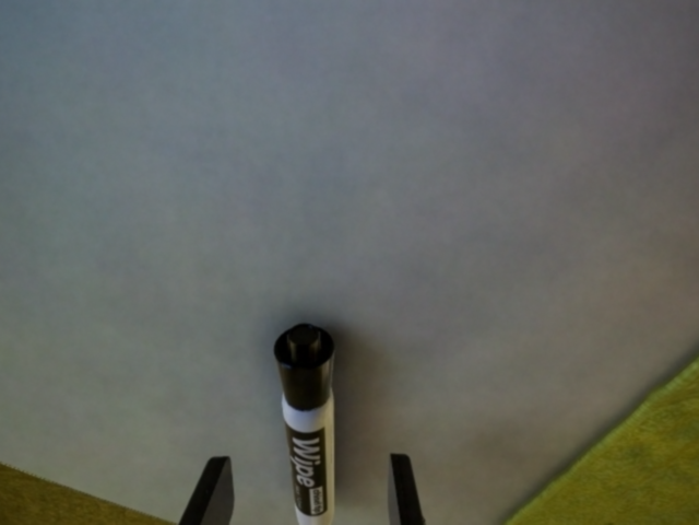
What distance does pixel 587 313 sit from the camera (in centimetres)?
12.6

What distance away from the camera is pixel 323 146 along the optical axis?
0.308 ft

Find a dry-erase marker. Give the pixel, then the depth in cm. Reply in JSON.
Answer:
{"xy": [312, 438], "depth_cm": 13.0}

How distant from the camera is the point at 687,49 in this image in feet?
0.275

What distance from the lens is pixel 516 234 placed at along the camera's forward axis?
0.357 feet

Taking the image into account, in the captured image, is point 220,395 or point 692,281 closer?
point 692,281

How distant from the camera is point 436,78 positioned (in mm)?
86

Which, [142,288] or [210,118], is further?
[142,288]

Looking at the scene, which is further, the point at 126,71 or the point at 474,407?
the point at 474,407

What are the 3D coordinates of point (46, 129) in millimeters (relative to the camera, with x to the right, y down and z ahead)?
(-76, -33, 90)

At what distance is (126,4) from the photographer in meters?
0.077

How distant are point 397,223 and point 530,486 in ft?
0.553

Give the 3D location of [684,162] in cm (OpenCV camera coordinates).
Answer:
(8.8, -2.6, 9.8)

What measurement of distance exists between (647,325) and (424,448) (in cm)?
10.2

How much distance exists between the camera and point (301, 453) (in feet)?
0.444

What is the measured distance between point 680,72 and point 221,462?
159 mm

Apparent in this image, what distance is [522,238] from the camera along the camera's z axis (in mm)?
110

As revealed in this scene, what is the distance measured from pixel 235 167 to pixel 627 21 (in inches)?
3.79
